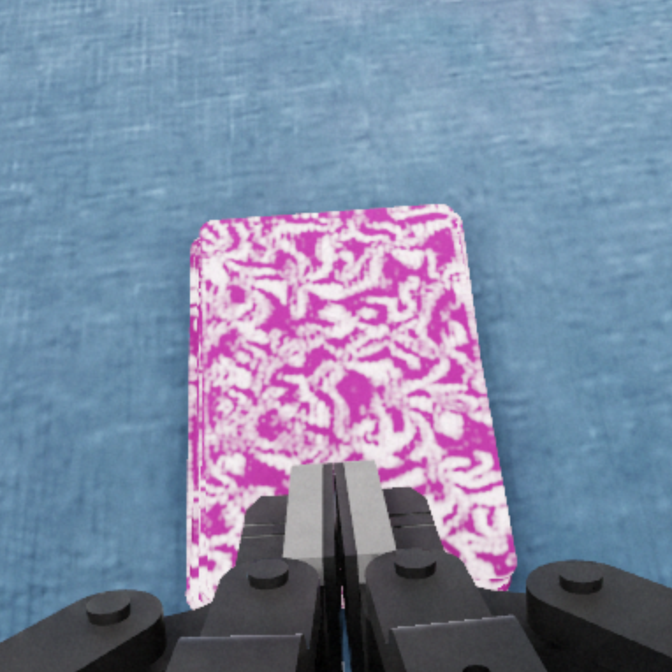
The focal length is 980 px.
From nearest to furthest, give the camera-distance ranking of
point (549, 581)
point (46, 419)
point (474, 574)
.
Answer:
point (549, 581), point (474, 574), point (46, 419)

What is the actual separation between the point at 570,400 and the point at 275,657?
0.127 m

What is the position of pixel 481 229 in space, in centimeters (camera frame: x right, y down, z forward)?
(3.3, -2.4, 22.7)

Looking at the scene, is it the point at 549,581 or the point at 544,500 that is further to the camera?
the point at 544,500

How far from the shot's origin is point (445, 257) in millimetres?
215

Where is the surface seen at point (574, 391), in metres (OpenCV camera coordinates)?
(0.049, 0.012, 0.204)

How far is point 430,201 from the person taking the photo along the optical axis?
23.1 cm

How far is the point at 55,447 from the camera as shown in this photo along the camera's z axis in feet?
0.656

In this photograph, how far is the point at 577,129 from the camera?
242 mm

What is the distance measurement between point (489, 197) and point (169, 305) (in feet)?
0.256

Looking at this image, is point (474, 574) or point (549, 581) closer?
point (549, 581)

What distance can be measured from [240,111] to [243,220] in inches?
1.61

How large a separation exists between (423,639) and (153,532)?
10.9 cm

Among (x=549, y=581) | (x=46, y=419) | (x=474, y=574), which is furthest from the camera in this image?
(x=46, y=419)

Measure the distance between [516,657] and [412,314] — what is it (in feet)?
0.411

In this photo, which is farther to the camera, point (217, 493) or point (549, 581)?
point (217, 493)

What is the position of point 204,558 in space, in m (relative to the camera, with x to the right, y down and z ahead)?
(-0.024, 0.041, 0.179)

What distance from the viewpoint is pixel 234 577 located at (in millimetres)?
116

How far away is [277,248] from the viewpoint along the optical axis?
217mm

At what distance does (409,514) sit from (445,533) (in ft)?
0.135

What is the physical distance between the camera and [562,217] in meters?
0.228

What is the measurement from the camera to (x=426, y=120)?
24.5 cm

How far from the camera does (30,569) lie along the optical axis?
18.6 centimetres
